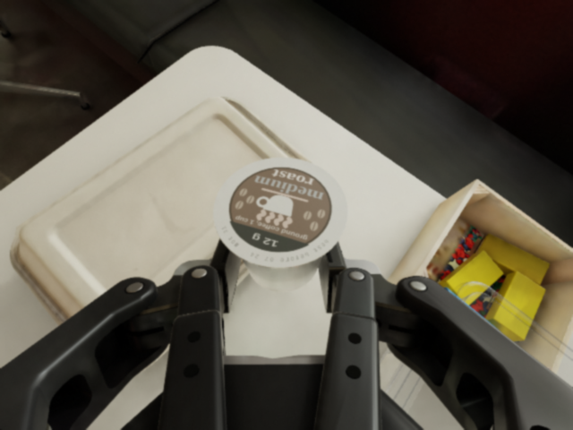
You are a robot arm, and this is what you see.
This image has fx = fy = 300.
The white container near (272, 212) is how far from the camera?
4.4 in.

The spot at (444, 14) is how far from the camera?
27.6 in.

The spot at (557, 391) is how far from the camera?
2.5 in.

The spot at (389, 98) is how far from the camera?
29.8 in.

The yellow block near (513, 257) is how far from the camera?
12.3 in.

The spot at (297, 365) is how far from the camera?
2.8 in.

